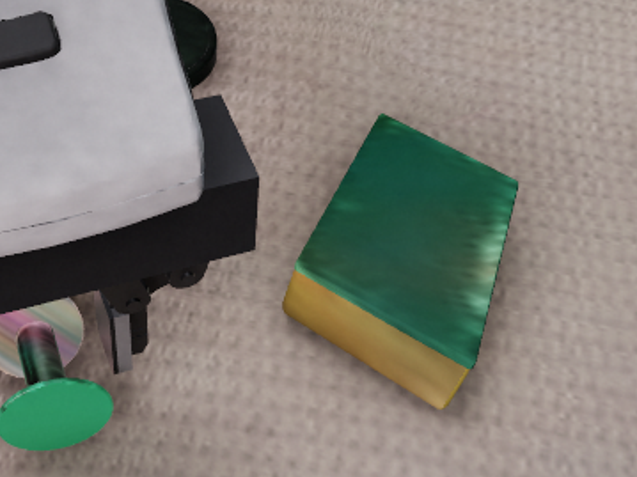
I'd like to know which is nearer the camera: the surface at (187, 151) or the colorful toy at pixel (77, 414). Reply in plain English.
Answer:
The nearer one is the surface at (187, 151).
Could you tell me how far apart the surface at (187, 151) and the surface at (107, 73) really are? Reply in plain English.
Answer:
Roughly 2.1 cm.
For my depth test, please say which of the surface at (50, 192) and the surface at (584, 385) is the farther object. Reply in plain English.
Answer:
The surface at (584, 385), it's more distant.
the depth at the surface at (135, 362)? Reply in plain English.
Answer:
Estimated at 44.0 cm.
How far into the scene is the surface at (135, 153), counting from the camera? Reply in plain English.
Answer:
Somewhere near 22.0 cm.
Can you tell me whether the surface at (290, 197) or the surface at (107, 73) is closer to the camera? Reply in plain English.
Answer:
The nearer one is the surface at (107, 73).
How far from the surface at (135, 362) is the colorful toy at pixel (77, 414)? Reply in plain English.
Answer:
My estimate is 4.2 cm.
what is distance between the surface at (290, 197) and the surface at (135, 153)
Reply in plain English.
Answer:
I get 27.7 cm.
